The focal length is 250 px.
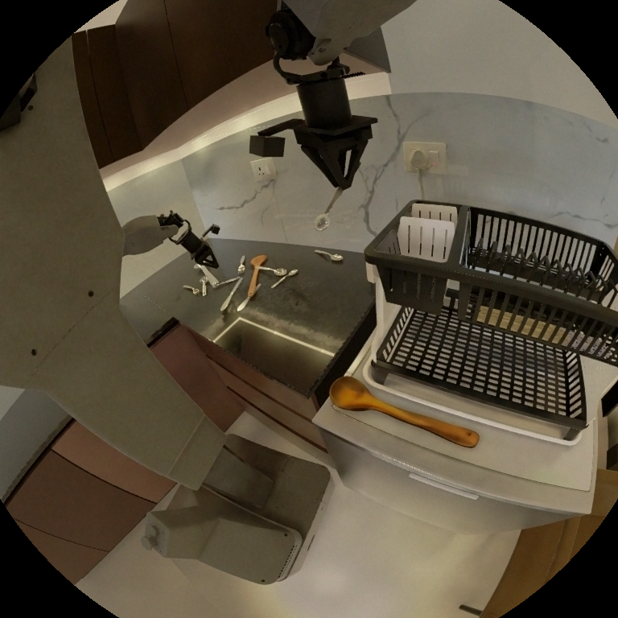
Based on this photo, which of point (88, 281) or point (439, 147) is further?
point (439, 147)

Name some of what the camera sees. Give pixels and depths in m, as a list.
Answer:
- orange wooden spoon (344, 395): 0.452 m
- white wall socket (414, 158): 0.536 m
- reddish-brown panel (125, 510): 0.672 m

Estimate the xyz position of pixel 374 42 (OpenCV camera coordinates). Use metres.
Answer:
(0.152, -0.620, 0.326)

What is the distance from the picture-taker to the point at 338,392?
1.495ft

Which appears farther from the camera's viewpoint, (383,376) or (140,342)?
(383,376)

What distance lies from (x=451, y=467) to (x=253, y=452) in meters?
0.814

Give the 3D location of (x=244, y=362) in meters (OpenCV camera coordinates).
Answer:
(-0.155, 0.128, 0.577)

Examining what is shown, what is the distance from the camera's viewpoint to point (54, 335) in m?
0.177

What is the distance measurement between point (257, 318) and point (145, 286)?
32.08 inches

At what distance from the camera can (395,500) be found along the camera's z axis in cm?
58.1

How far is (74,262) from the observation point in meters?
0.196

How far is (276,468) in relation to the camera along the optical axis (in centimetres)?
82.2

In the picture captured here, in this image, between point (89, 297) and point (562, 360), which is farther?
point (562, 360)

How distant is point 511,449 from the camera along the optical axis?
0.283m

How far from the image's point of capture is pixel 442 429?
352 mm

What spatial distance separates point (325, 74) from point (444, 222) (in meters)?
0.260

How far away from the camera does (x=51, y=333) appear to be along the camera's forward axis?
0.173 metres

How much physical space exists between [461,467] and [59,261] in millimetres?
624
